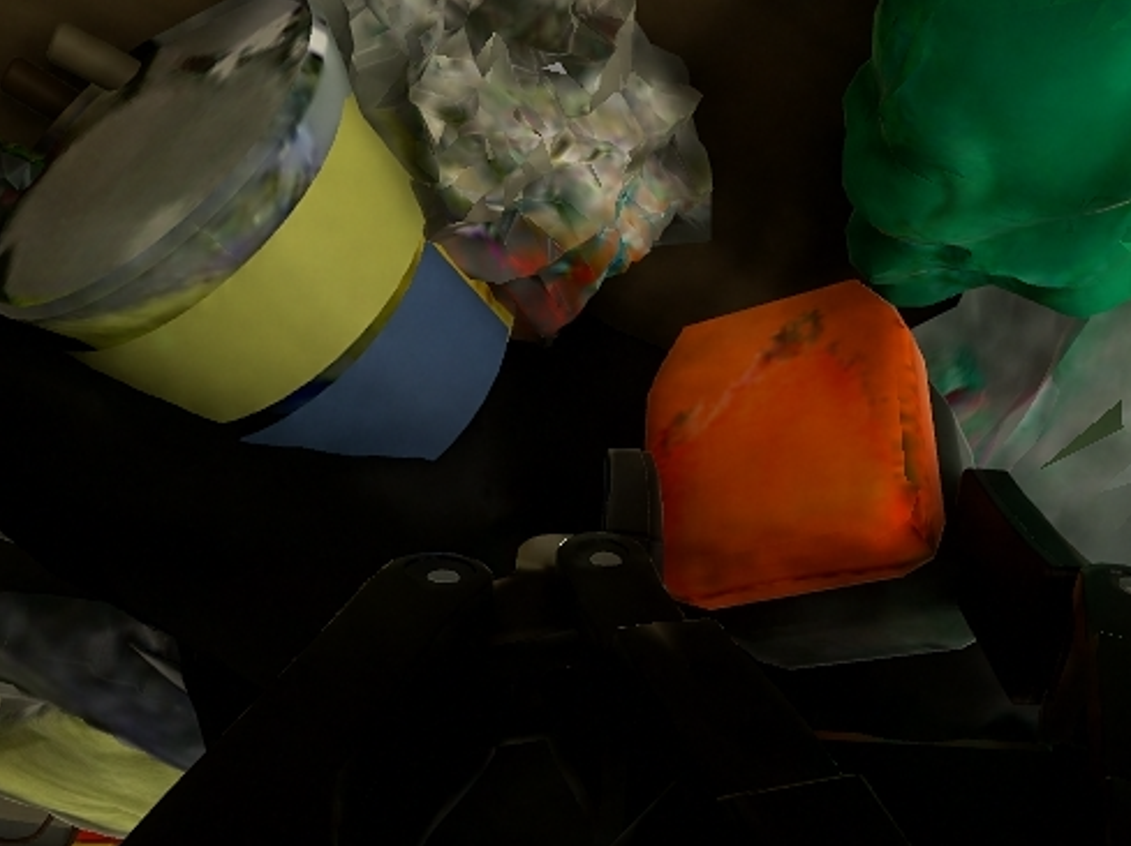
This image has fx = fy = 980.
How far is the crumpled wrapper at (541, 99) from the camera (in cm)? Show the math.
Actual size ~ 5.0 cm
Edge pixels: (411, 176), (647, 37)
Apparent size = sqrt((647 - 411)**2 + (176 - 37)**2) = 274 px
Distance from the camera = focal length * actual size / apparent size = 980 * 5.0 / 274 = 17.9 cm
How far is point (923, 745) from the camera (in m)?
0.096
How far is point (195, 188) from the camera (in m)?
0.147
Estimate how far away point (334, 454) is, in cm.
17.4
